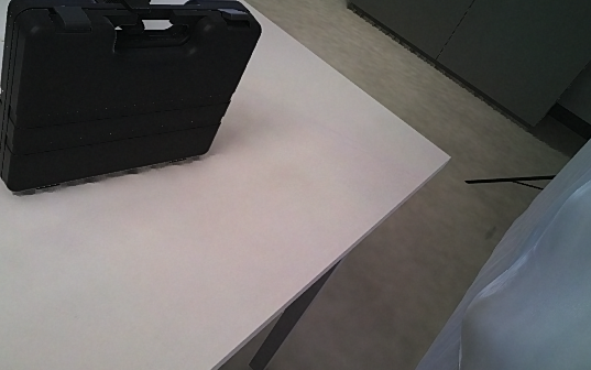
From the viewpoint of this photo, the black carrying case at pixel (x=185, y=78) is 61.3 centimeters away.
The surface at (x=266, y=304) sits 62.4 centimeters from the camera.
Seen from the camera, the surface at (x=221, y=54) lies at a depth of 62.0 centimeters.
The surface at (x=306, y=187) sits 81.1 centimeters from the camera.
Looking through the camera, the surface at (x=230, y=235) is about 68.0 centimeters away.
The surface at (x=323, y=279) is at a depth of 118.3 centimeters.
The surface at (x=369, y=295) has a depth from the camera of 180.1 centimeters.
The depth of the surface at (x=435, y=312) is 187.1 centimeters.
